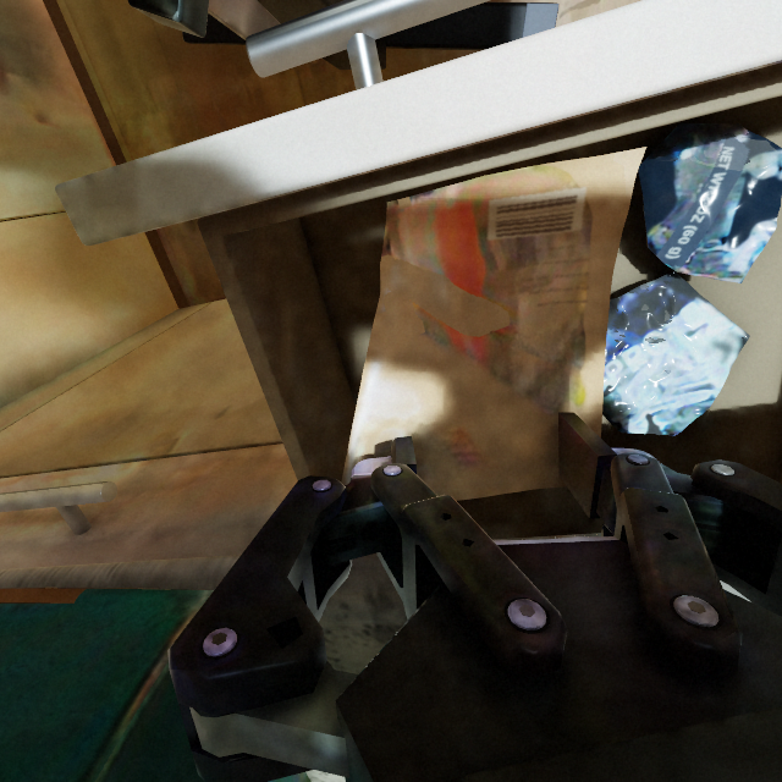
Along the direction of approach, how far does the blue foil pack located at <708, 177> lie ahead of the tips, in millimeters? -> 31mm
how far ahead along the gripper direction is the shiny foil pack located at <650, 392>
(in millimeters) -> 39mm
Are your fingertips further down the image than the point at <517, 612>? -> no
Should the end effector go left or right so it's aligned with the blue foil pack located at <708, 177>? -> right
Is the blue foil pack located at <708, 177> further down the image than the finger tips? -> no
